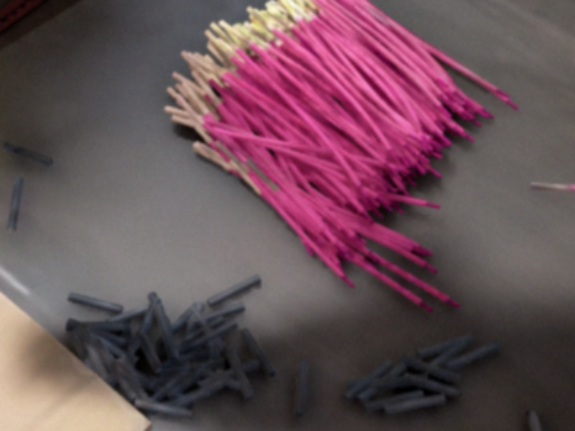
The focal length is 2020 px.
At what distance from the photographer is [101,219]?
2.364ft

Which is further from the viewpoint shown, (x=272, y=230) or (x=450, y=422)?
(x=272, y=230)

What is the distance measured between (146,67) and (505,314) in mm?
170

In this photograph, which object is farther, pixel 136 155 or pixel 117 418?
pixel 136 155

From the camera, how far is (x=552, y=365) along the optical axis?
68.0 centimetres

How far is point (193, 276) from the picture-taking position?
0.705 m

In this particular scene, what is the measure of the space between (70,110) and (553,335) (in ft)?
0.652

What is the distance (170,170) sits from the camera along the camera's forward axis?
28.83 inches

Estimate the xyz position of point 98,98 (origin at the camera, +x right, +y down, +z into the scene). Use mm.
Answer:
(-70, -43, 753)

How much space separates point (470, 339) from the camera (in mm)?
683

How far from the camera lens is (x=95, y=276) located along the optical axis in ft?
2.319

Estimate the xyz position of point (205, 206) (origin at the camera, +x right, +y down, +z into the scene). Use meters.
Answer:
(-0.029, -0.003, 0.722)

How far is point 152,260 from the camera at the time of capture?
27.94 inches

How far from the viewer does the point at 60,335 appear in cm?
69.3

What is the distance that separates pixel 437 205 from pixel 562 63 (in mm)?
86

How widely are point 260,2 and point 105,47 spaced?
0.062m
